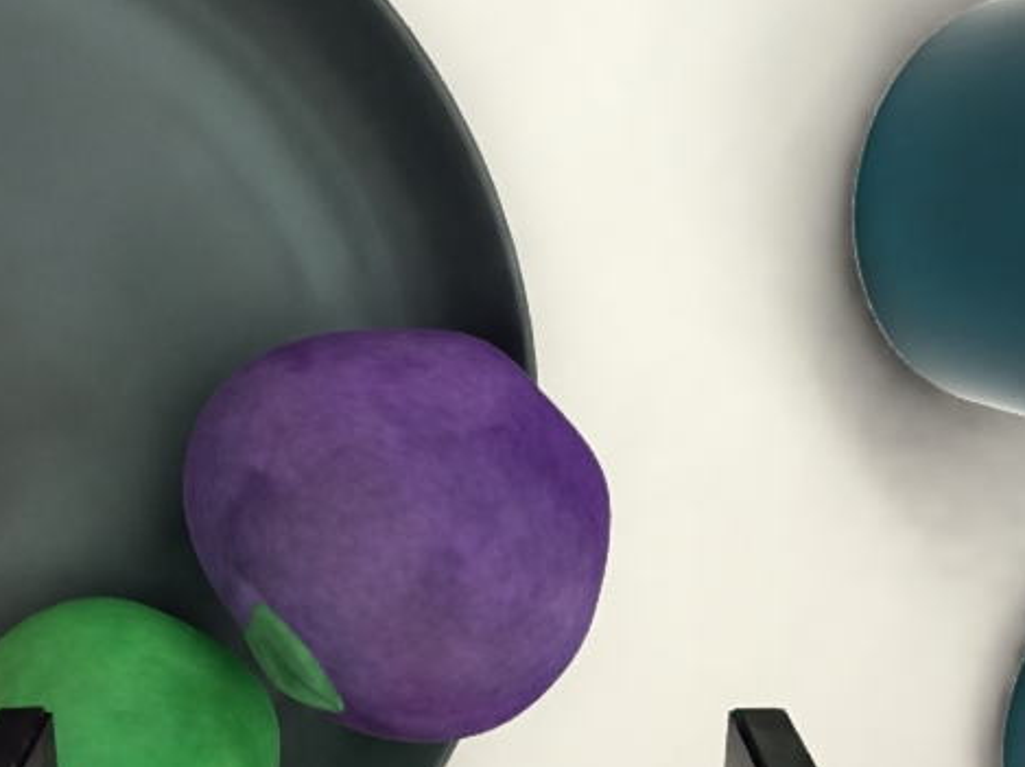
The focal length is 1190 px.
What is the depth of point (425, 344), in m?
0.212
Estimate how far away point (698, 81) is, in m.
0.282
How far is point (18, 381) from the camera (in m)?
0.236
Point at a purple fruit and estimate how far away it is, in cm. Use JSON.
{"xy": [455, 597], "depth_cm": 18.3}
